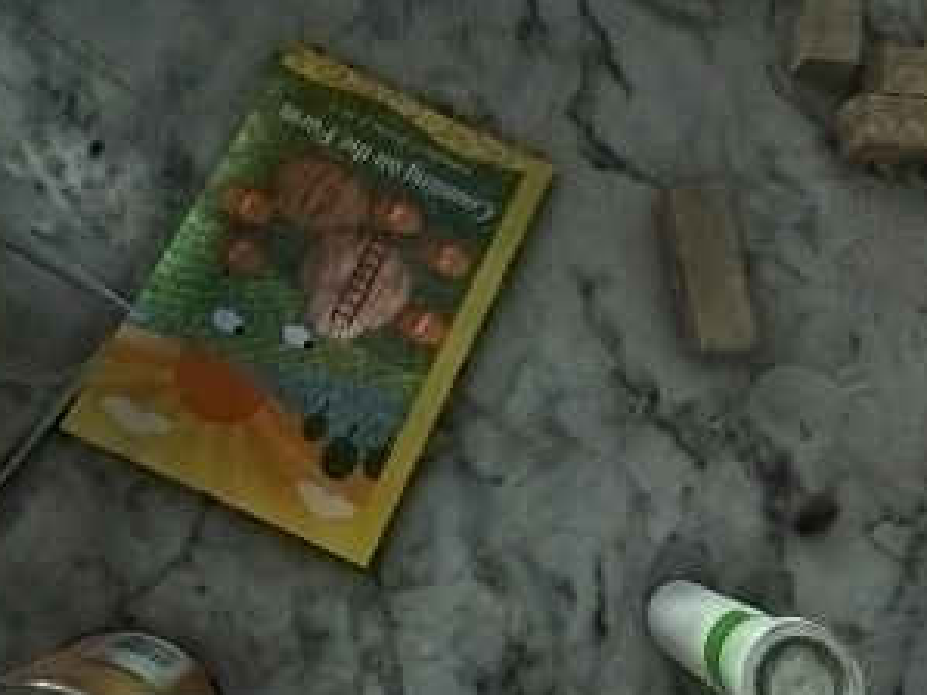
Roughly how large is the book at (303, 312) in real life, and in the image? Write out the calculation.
Actual span ≈ 19.0 cm
Opposite edges: (214, 496), (407, 99)
Span in pixels = sqrt((407 - 214)^2 + (496 - 99)^2) = 441 px
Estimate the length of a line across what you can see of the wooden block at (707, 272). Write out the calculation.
Actual span ≈ 7.6 cm
Opposite edges: (690, 183), (724, 353)
Span in pixels = sqrt((724 - 690)^2 + (353 - 183)^2) = 173 px
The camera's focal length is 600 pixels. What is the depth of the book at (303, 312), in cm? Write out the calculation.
Depth = focal length * actual span / span in pixels = 600 * 19.0 / 441 = 25.9 cm
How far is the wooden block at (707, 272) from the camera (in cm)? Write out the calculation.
Depth = focal length * actual span / span in pixels = 600 * 7.6 / 173 = 26.4 cm
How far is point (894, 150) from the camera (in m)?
0.27
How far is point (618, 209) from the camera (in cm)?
27.6
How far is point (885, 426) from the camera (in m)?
0.26
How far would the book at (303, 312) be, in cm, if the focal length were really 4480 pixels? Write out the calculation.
Depth = focal length * actual span / span in pixels = 4480 * 19.0 / 441 = 193.0 cm
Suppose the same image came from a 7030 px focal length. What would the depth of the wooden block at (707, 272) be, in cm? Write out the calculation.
Depth = focal length * actual span / span in pixels = 7030 * 7.6 / 173 = 308.8 cm
